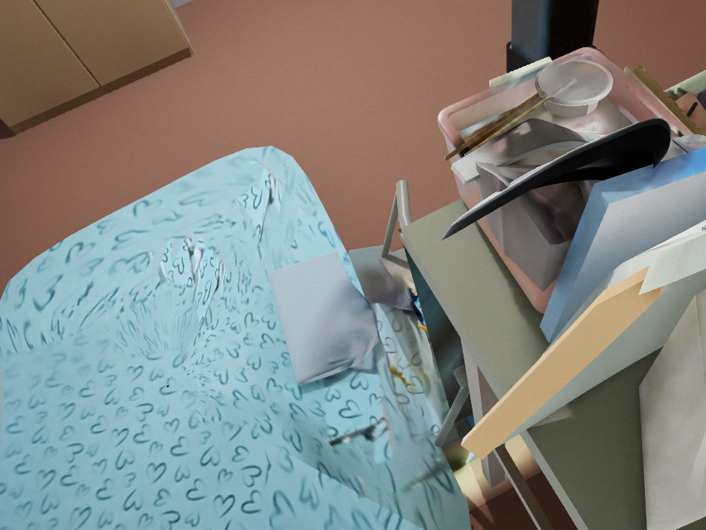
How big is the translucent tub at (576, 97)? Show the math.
Actual span ≈ 8.2 cm
Opposite edges: (540, 95), (613, 80)
Apparent span = √((613 - 540)² + (95 - 80)²) = 75 px
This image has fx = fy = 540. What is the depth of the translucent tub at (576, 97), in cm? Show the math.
Depth = focal length × actual span / apparent span = 540 × 8.2 / 75 = 59.0 cm
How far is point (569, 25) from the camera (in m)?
1.161
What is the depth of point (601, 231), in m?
0.433
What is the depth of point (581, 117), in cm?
62.9
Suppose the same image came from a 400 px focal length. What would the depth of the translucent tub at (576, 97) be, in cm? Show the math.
Depth = focal length × actual span / apparent span = 400 × 8.2 / 75 = 43.7 cm
